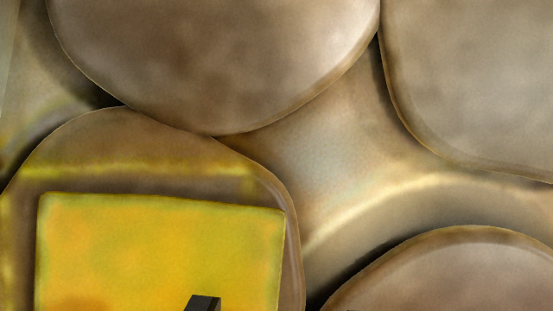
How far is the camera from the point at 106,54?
181mm

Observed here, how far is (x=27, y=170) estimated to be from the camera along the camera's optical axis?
18.8 centimetres

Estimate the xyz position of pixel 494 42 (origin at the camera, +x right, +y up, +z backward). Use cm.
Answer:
(6.2, 3.2, -17.8)

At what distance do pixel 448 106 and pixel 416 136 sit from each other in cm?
1.4

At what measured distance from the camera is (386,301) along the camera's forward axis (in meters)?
0.189

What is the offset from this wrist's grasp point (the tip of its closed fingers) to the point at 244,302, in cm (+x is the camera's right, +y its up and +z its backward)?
(-1.0, 0.2, -4.0)

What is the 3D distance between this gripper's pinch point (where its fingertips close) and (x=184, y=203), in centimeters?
5.6

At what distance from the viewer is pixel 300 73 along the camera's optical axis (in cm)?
18.2

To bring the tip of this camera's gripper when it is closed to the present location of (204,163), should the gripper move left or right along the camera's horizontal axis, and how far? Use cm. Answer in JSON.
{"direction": "left", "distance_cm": 2.2}

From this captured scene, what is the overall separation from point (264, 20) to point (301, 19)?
0.034 feet

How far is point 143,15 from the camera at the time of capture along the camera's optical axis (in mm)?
179

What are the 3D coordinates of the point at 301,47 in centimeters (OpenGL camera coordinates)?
(0.7, 3.1, -18.1)

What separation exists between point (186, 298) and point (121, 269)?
0.021 m

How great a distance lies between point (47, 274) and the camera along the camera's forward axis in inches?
7.40

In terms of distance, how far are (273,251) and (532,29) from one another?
0.320ft

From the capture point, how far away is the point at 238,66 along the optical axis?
0.593 ft

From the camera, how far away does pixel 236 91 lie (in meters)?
0.182

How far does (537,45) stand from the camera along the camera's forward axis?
178 millimetres

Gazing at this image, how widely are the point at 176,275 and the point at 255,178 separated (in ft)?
0.122

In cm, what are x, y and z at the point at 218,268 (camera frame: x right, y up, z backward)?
(-1.7, -3.4, -18.7)

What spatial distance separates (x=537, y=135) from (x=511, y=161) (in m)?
0.011
